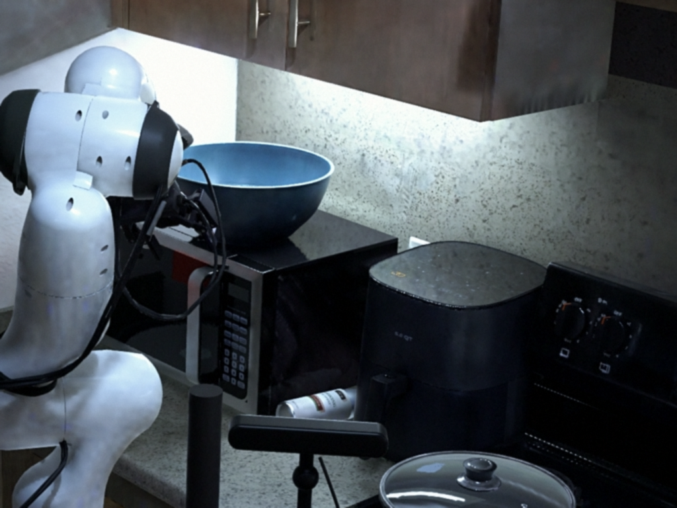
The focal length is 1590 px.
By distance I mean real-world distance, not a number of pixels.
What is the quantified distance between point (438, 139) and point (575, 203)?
11.87 inches

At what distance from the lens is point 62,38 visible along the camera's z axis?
108.20 inches

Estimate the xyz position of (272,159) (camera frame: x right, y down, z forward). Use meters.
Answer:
(-0.116, -0.166, 2.791)

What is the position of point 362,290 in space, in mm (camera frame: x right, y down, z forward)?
(41, 61, 2700)

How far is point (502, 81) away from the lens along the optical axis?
2.252 meters

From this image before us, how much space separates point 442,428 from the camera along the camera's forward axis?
244.2cm

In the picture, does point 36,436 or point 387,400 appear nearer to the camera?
point 36,436

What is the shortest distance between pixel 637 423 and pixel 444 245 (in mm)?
466

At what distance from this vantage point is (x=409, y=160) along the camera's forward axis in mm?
2769

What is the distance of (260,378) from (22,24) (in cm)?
72.5

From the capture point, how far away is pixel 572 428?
244.8 centimetres

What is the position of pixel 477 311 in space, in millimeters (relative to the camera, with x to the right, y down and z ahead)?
(208, 86, 2388)

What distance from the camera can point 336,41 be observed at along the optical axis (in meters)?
2.420

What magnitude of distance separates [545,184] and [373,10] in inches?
16.90

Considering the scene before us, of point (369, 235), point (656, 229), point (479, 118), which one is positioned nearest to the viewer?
point (479, 118)

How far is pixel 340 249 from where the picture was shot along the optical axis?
2.651 metres

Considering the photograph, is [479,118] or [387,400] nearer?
[479,118]

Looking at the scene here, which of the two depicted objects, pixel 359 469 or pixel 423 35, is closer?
pixel 423 35

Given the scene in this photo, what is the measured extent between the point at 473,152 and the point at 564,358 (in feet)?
1.406

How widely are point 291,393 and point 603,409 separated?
533 millimetres

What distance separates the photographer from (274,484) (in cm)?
243.3

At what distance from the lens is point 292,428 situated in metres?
1.715

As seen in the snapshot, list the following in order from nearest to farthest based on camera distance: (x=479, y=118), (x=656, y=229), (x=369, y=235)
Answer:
(x=479, y=118)
(x=656, y=229)
(x=369, y=235)
